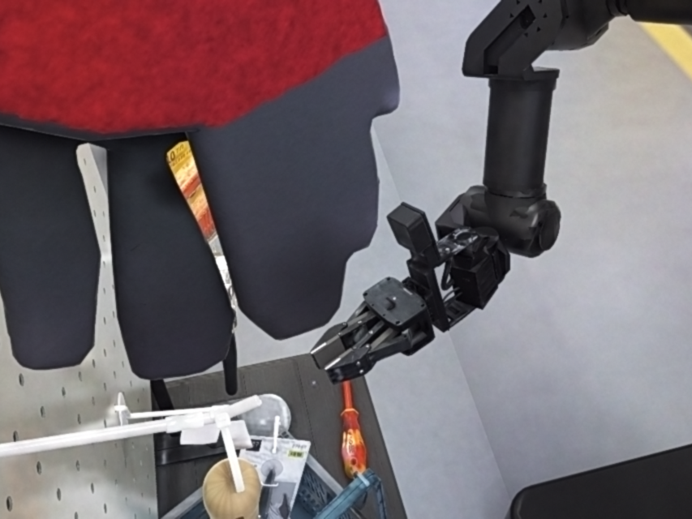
depth reading for the trowel near (225, 481): 0.229 m
front-most of the spot at (146, 165), the spot at (392, 509): the spot at (146, 165)
the spot at (272, 336) camera range: 0.159 m
sensor-to-spot at (38, 146) distance: 0.112 m
the spot at (263, 364) depth (from camera): 1.020 m
the spot at (109, 369) depth: 0.498 m
the spot at (72, 173) z distance from camera: 0.117 m
